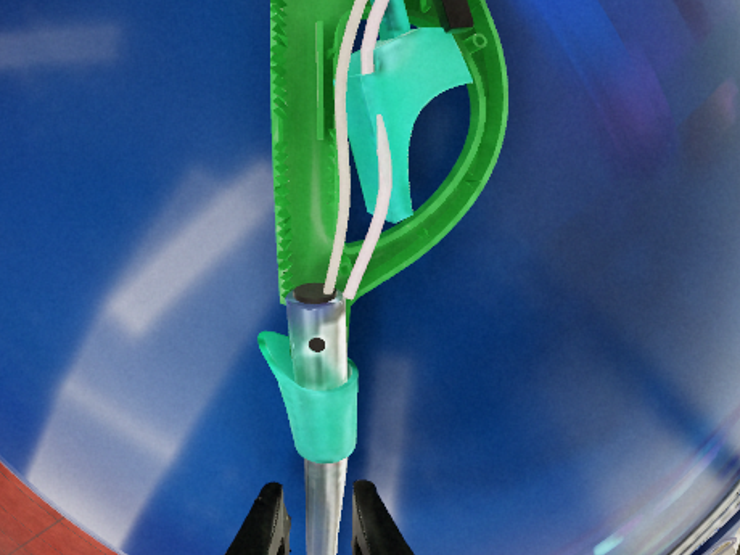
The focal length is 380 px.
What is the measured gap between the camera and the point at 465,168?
0.218ft

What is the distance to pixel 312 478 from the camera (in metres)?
0.077

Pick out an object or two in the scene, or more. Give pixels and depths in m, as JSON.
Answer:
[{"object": "metal tube", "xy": [312, 367], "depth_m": 0.064}]

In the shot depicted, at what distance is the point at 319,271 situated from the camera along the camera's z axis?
0.247ft

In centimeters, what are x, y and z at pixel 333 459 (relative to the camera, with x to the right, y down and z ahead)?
(-0.7, 3.8, 7.1)

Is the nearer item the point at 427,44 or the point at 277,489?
the point at 427,44

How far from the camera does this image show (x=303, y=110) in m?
0.065

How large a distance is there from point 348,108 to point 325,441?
0.201 ft

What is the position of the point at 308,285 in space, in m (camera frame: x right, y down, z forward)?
(-0.011, 0.001, 0.066)

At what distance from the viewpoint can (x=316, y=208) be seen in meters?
0.071

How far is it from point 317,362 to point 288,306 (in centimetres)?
1.1

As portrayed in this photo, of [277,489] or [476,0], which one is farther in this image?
[277,489]

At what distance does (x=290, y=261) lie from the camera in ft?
0.239

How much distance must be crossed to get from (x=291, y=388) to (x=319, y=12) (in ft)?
0.234

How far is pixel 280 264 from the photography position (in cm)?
6.9

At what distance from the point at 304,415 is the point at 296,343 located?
15mm

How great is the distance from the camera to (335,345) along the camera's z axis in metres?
0.064

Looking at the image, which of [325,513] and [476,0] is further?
[325,513]
